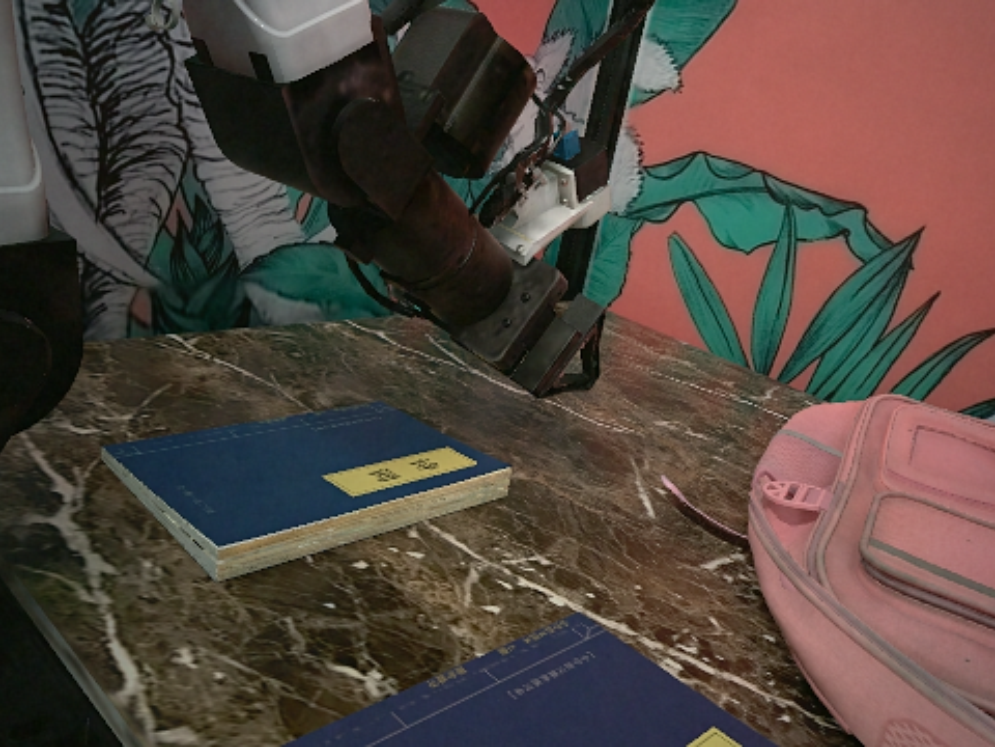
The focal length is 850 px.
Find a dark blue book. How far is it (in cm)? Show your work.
Position in the image: (332, 455)
Edges: (153, 515), (497, 459)
Size in the image = sqrt((497 - 153)^2 + (515 - 459)^2) = 349 px
True size ≈ 19.2 cm
Depth = focal length * true size / size in the image = 850 * 19.2 / 349 = 46.8 cm
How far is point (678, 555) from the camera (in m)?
0.498
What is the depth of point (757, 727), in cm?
37.1
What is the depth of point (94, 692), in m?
0.318
